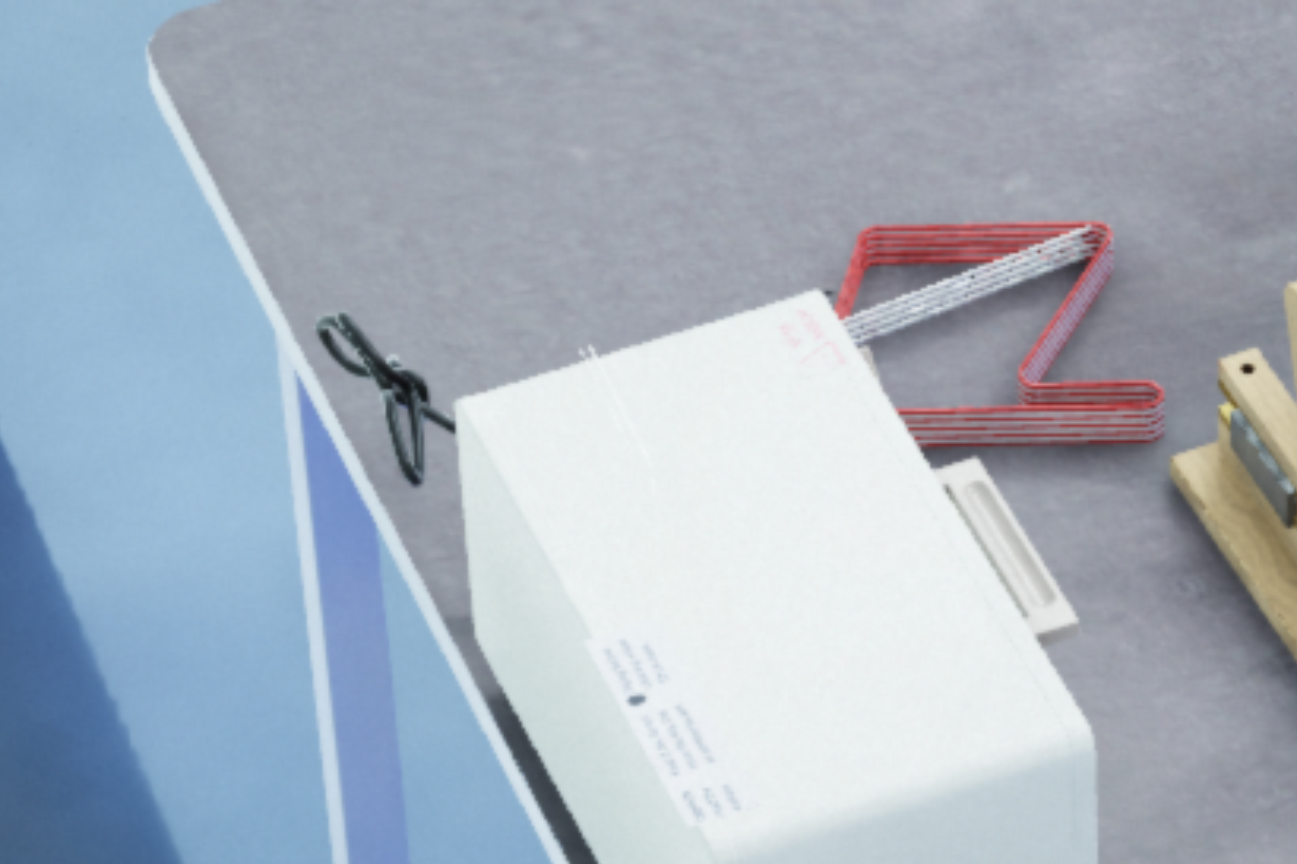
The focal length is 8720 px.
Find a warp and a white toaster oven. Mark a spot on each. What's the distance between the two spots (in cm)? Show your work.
Warp: at (1042, 403), depth ≈ 465.5 cm
White toaster oven: at (795, 656), depth ≈ 427.3 cm
Offset in the image plane ≈ 21.3 cm
Depth offset = 465.5 − 427.3 = 38.2 cm
Straight-line distance = √(offset in the image plane² + depth offset²) = √(21.3² + 38.2²) = 43.7 cm
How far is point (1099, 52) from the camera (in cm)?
486.7
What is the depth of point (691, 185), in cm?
481.9
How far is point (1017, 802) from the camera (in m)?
4.233
